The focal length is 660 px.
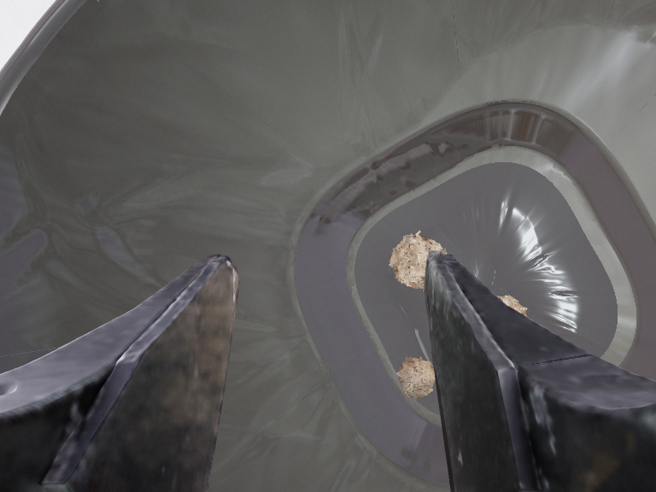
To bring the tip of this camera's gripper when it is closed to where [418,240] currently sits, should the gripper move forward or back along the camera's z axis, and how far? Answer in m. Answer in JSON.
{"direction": "forward", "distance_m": 0.270}

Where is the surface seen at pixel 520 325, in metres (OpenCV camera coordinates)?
(0.029, 0.012, 0.098)

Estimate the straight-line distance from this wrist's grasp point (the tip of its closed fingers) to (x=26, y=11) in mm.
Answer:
390

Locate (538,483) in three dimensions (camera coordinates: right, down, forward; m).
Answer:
(0.024, 0.027, 0.075)

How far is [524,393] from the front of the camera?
0.079 m

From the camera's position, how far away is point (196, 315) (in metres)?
0.117

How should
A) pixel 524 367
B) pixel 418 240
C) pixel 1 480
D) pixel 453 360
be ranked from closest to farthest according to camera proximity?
1. pixel 1 480
2. pixel 524 367
3. pixel 453 360
4. pixel 418 240

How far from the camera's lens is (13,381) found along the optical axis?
0.080 metres

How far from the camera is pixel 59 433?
2.86 inches

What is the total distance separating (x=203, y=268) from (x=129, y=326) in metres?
0.033

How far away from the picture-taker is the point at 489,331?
0.096 metres

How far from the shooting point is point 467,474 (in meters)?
0.108

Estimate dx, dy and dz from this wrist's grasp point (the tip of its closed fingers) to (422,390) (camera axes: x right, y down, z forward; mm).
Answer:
(58, 90, 263)

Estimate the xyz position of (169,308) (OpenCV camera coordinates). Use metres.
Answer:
(-0.026, 0.010, 0.109)

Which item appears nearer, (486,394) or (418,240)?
(486,394)

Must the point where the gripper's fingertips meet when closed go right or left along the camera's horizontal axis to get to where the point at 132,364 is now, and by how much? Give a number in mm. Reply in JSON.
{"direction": "left", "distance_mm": 26}

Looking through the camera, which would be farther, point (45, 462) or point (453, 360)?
point (453, 360)

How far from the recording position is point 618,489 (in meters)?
0.052

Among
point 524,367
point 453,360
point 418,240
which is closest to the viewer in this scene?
point 524,367

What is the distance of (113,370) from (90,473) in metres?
0.016

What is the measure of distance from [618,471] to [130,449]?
0.198 ft

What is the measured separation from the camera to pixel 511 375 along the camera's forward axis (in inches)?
3.23

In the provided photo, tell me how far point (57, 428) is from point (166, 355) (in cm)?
2.9

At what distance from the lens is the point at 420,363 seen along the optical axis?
41.2 centimetres

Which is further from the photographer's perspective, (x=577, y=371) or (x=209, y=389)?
(x=209, y=389)

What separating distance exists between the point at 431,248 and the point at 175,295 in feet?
1.017
